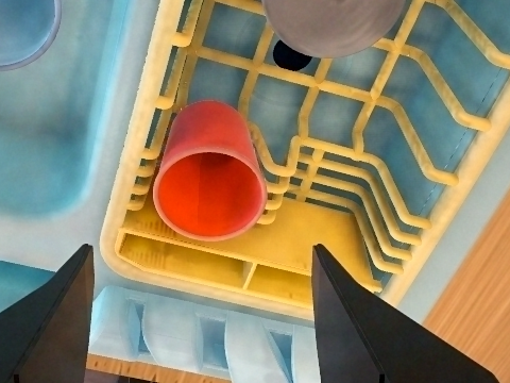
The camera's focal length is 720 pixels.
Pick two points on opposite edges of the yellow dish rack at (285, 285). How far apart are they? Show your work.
True span: about 13.2 cm
Edges: (136, 96), (480, 174)
Span in pixels = sqrt((480 - 136)^2 + (174 - 96)^2) = 353 px
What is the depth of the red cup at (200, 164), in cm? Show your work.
True span: about 5.6 cm
Edges: (182, 109), (225, 239)
Span in pixels = sqrt((225 - 182)^2 + (239 - 109)^2) = 137 px
Distance from the camera = focal length * true span / span in pixels = 720 * 5.6 / 137 = 29.4 cm
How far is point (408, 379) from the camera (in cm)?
13.6
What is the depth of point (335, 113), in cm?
32.8
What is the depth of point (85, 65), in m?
0.317
